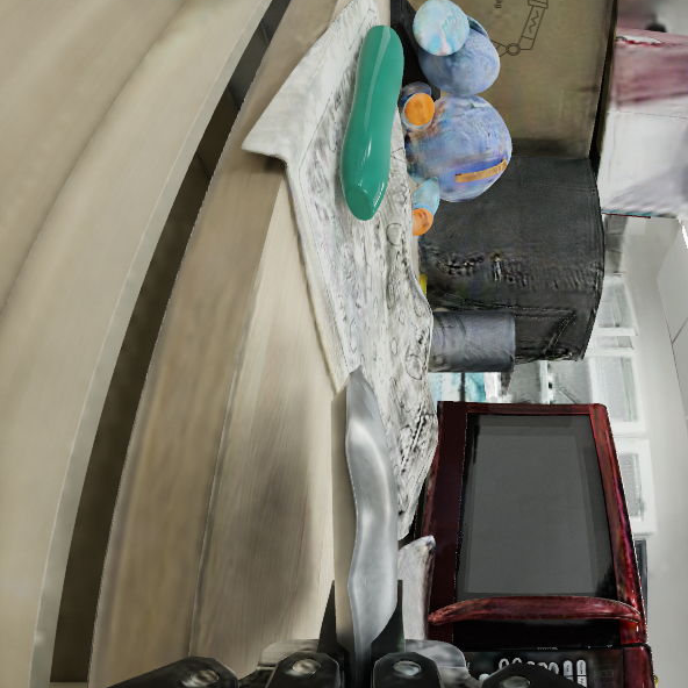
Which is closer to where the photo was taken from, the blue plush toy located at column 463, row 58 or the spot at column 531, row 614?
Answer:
the spot at column 531, row 614
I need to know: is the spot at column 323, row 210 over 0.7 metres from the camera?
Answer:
no
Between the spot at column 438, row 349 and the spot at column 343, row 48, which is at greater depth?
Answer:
the spot at column 438, row 349
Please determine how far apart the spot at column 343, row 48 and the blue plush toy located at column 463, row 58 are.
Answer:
approx. 0.285 metres
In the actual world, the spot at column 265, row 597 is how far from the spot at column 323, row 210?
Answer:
approx. 0.202 metres
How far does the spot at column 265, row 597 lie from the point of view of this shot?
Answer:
approx. 0.218 metres
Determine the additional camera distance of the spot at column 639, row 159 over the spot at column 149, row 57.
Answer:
approx. 0.568 metres
